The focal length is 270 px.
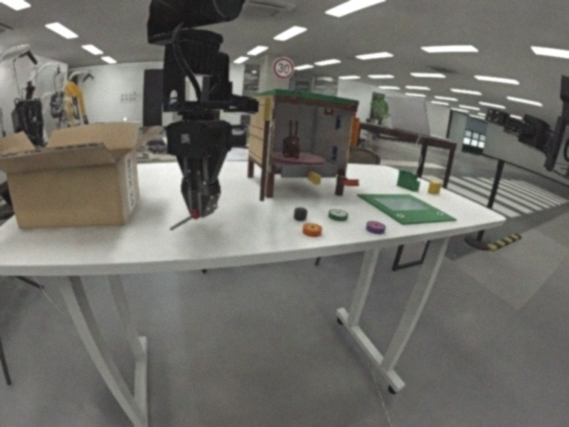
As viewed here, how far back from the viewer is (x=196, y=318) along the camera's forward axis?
48.91 inches

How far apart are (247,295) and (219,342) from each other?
0.375 metres

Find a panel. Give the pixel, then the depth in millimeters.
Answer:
(398,207), 570 millimeters

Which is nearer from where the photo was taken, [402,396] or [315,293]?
[402,396]

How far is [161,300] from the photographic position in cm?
131.8

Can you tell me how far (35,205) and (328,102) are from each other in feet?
1.875

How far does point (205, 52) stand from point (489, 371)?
5.301ft

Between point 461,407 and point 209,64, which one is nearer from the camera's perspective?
point 209,64

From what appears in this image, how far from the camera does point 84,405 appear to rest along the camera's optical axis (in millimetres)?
657

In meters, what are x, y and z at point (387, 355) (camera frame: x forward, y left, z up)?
(0.921, -0.403, -0.554)

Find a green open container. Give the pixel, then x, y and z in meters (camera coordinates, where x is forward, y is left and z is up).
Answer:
(410, 180), at (0.738, -0.365, 0.096)

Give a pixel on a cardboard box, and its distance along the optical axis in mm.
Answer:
[76, 170], 325 mm

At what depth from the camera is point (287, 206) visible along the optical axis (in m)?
0.527

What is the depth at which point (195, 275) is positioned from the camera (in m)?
1.571

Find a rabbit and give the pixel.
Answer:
(290, 141)

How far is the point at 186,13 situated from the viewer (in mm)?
269

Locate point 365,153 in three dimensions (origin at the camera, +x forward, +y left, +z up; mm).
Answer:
(1997, -618, 454)

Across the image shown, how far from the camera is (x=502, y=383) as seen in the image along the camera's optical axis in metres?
0.841

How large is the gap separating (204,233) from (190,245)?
0.134 feet

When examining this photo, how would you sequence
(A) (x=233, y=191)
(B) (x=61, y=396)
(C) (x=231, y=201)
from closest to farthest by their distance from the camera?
1. (C) (x=231, y=201)
2. (A) (x=233, y=191)
3. (B) (x=61, y=396)

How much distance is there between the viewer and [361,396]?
893 millimetres
